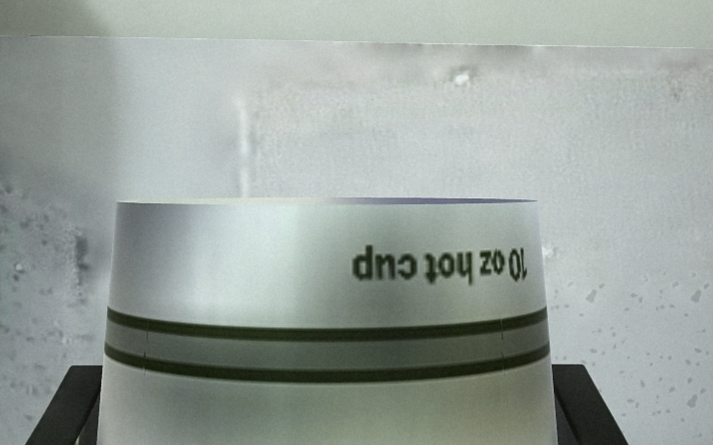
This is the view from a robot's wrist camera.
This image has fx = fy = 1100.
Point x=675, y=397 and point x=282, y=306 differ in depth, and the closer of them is point x=282, y=306.
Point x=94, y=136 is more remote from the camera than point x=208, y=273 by 63.9 cm.
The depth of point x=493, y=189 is 81.2 cm.
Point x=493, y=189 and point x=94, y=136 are 29.1 cm apart.
